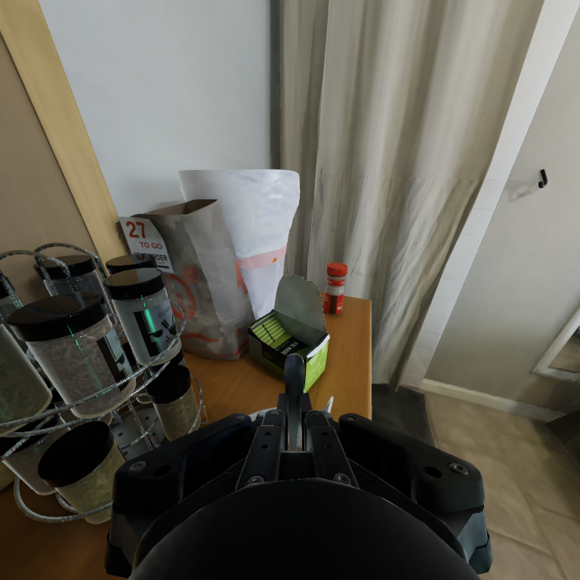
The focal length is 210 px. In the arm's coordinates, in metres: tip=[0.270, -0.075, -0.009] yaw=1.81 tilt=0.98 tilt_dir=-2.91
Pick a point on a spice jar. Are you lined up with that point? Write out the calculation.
Spice jar: at (91, 488)
Going straight down, the gripper lands at: (292, 447)
Offset right in the image ~ -0.171 m
Offset up in the image ~ -0.019 m
Image right, in the arm's axes = (cos(yaw), sin(yaw)) = (cos(1.81), sin(1.81)) = (-0.237, 0.972)
Image up, in the arm's axes = (-sin(yaw), cos(yaw)) = (-0.972, -0.237)
Move = offset right * image right + offset up * image up = -0.171 * (-0.237, 0.972) + (-0.019) * (-0.972, -0.237) = (0.059, -0.162) m
Target = tip + move = (0.270, -0.075) + (0.059, -0.162) = (0.329, -0.237) m
Length of the move = sqrt(0.059**2 + (-0.162)**2) = 0.172 m
Lined up (within 0.02 m)? 0.172 >= 0.02, so no
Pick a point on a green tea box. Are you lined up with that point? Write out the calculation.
Green tea box: at (287, 328)
Going straight down, the gripper lands at: (292, 447)
Offset right in the image ~ -0.008 m
Offset up in the image ~ 0.239 m
Image right, in the arm's axes = (cos(yaw), sin(yaw)) = (cos(1.81), sin(1.81)) = (-0.237, 0.972)
Image up, in the arm's axes = (-sin(yaw), cos(yaw)) = (-0.972, -0.237)
Move = offset right * image right + offset up * image up = -0.008 * (-0.237, 0.972) + 0.239 * (-0.972, -0.237) = (-0.230, -0.064) m
Target = tip + move = (0.270, -0.075) + (-0.230, -0.064) = (0.040, -0.139) m
Length of the move = sqrt((-0.230)**2 + (-0.064)**2) = 0.239 m
Lined up (within 0.02 m)? 0.239 >= 0.02, so no
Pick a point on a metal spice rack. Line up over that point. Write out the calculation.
Metal spice rack: at (128, 430)
Going straight down, the gripper lands at: (292, 447)
Offset right in the image ~ -0.220 m
Offset up in the image ~ 0.065 m
Image right, in the arm's axes = (cos(yaw), sin(yaw)) = (cos(1.81), sin(1.81)) = (-0.237, 0.972)
Image up, in the arm's axes = (-sin(yaw), cos(yaw)) = (-0.972, -0.237)
Move = offset right * image right + offset up * image up = -0.220 * (-0.237, 0.972) + 0.065 * (-0.972, -0.237) = (-0.011, -0.229) m
Target = tip + move = (0.270, -0.075) + (-0.011, -0.229) = (0.259, -0.304) m
Length of the move = sqrt((-0.011)**2 + (-0.229)**2) = 0.229 m
Lined up already (within 0.02 m)? 0.229 >= 0.02, so no
